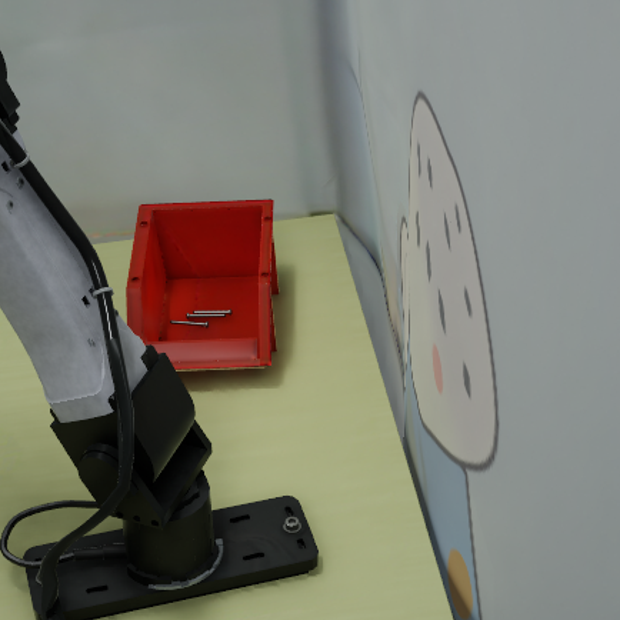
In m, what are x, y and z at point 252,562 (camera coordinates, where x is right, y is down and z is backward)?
(-0.040, 0.174, -1.268)

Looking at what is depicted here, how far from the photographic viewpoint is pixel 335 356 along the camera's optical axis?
4.844 feet

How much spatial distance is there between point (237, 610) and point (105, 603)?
9.0cm

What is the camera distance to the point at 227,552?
4.190ft

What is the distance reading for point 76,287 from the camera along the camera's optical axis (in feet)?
3.81

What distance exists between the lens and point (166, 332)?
1.50 meters

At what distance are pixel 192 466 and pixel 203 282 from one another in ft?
1.14

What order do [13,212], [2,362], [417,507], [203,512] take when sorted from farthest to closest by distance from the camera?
1. [2,362]
2. [417,507]
3. [203,512]
4. [13,212]

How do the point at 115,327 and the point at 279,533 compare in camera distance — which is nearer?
the point at 115,327

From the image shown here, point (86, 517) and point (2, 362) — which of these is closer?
point (86, 517)

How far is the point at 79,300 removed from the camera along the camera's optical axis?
1.16 meters

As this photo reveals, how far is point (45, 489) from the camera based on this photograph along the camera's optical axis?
1.36m

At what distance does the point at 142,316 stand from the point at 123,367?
0.970ft

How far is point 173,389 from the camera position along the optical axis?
48.02 inches

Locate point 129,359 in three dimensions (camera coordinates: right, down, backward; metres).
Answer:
(-0.118, 0.032, -1.193)

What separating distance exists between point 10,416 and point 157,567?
0.24 meters

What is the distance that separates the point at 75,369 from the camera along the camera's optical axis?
3.843ft
